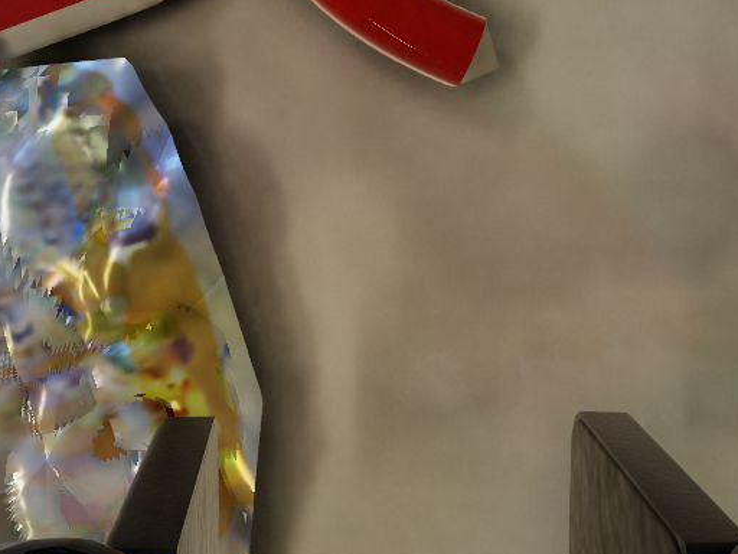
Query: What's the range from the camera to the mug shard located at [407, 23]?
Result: Close to 13.0 centimeters.
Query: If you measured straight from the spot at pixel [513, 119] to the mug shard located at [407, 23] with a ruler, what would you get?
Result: 2.4 centimeters or so.
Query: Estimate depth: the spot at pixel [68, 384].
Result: Close to 12.9 centimeters.
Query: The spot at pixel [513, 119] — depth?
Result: 14.7 centimeters, roughly.
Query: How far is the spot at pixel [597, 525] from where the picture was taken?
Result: I'd say 11.1 centimeters.
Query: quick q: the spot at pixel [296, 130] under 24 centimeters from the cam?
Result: yep
